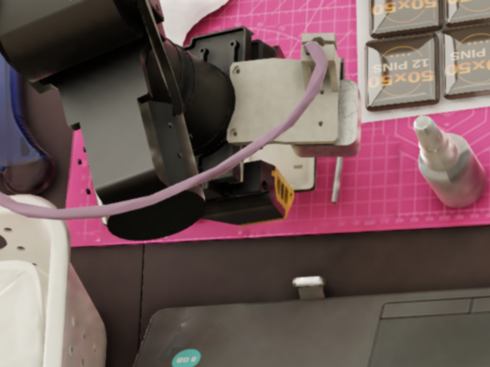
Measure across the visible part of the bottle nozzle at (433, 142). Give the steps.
Actual span ≈ 1.9 cm
Opposite edges: (420, 151), (447, 134)
Span in pixels = sqrt((447 - 420)^2 + (151 - 134)^2) = 32 px
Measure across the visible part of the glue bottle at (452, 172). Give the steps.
Actual span ≈ 3.3 cm
Opposite edges: (432, 187), (475, 156)
Span in pixels = sqrt((475 - 432)^2 + (187 - 156)^2) = 53 px
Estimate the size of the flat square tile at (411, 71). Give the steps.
Actual span ≈ 5.1 cm
Opposite edges: (364, 74), (439, 70)
Span in pixels = sqrt((439 - 364)^2 + (74 - 70)^2) = 75 px
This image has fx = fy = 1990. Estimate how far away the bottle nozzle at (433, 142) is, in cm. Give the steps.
Depth = focal length * actual span / span in pixels = 1990 * 1.9 / 32 = 118.2 cm
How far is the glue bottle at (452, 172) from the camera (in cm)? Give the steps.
Depth = focal length * actual span / span in pixels = 1990 * 3.3 / 53 = 123.9 cm
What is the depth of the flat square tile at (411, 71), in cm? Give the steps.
Depth = focal length * actual span / span in pixels = 1990 * 5.1 / 75 = 135.3 cm
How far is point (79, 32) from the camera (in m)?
1.06
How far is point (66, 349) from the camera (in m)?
1.25
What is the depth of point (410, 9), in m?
1.32
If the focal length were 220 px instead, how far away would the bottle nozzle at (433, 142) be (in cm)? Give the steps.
Depth = focal length * actual span / span in pixels = 220 * 1.9 / 32 = 13.1 cm
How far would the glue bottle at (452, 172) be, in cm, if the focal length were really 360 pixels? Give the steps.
Depth = focal length * actual span / span in pixels = 360 * 3.3 / 53 = 22.4 cm
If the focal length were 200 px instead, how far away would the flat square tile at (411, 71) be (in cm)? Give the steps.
Depth = focal length * actual span / span in pixels = 200 * 5.1 / 75 = 13.6 cm
